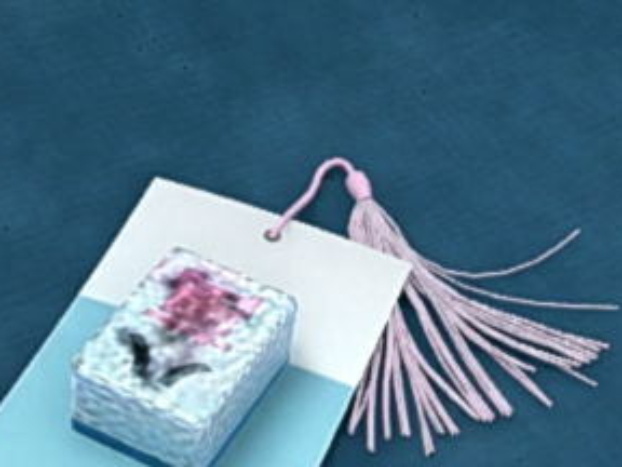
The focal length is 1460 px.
Prompt: distance camera pixel column 249, row 76
A rough figure will do. Don't use digits.
Response: forty-one centimetres

Prompt: Calculate the distance from pixel column 171, row 372 to the small floral block at column 214, row 353. A rough figure will do. Don't use digits.
Response: one centimetre

Prompt: Compute the depth of pixel column 217, row 314 in camera coordinates. A rough figure will do. Don't use digits.
Response: thirty-one centimetres

Prompt: Which object lies further away from the lens, pixel column 400, row 109 or pixel column 171, row 372?
Response: pixel column 400, row 109

Prompt: Distance from pixel column 400, row 109 to pixel column 217, row 314? A rough figure will do. Don't use digits.
Response: twelve centimetres

Prompt: Work out how far the small floral block at column 214, row 353 is from the camera's viewpoint. A rough figure will do. Don't use digits.
Response: thirty centimetres

